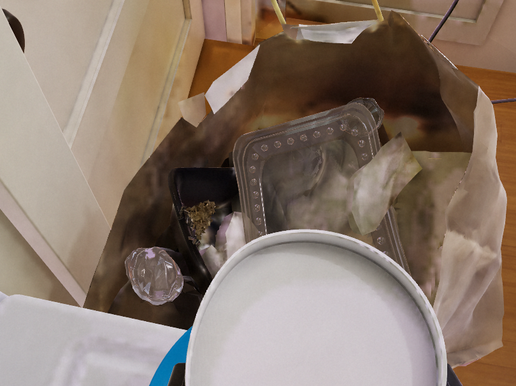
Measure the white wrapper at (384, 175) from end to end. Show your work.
Physical size ≈ 8.5 cm
Edges: (349, 222), (408, 144)
Apparent size = √((408 - 349)² + (222 - 144)²) = 98 px
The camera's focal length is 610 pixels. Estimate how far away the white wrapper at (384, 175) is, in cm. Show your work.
Distance from the camera = focal length · physical size / apparent size = 610 · 8.5 / 98 = 52.9 cm
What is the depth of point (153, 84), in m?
1.250
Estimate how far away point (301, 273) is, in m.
0.144
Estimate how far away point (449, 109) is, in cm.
54.9
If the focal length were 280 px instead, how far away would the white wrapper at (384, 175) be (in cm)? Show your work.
Distance from the camera = focal length · physical size / apparent size = 280 · 8.5 / 98 = 24.3 cm
